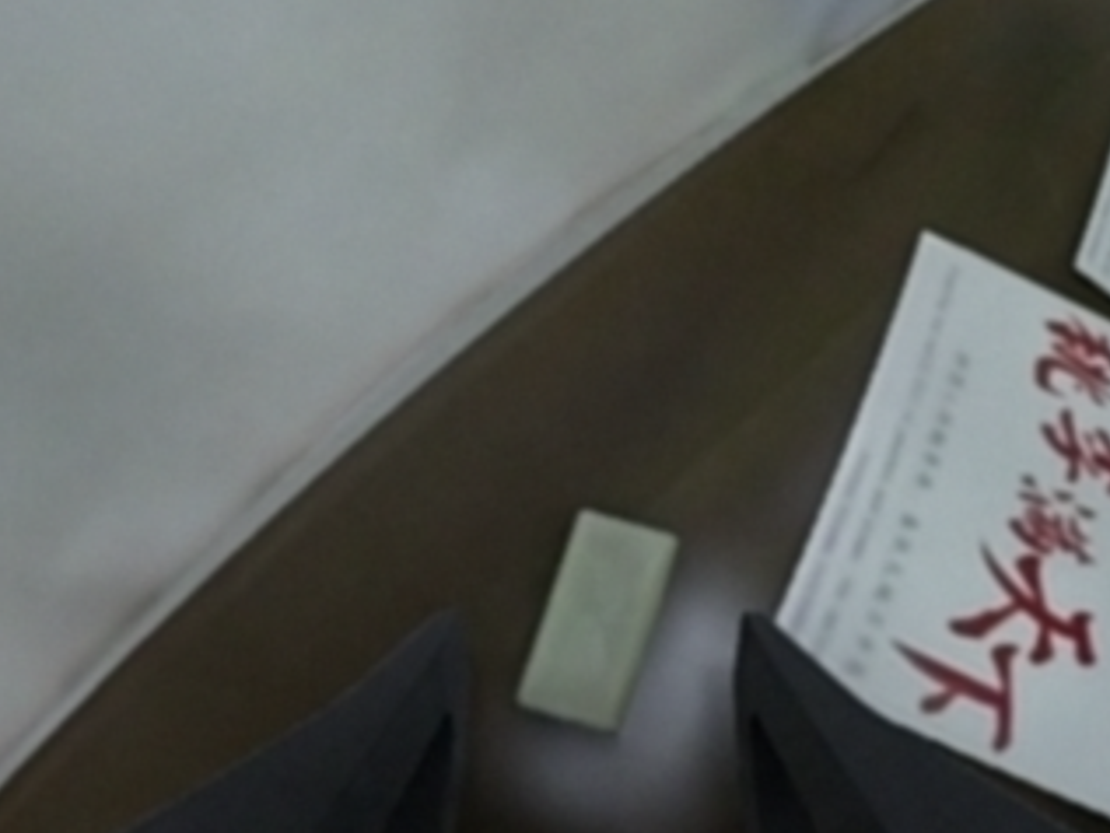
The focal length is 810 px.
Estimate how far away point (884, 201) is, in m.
0.177
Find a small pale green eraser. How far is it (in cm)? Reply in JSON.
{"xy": [590, 617], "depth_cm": 13.5}
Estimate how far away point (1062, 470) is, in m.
0.149
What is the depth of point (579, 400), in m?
0.159
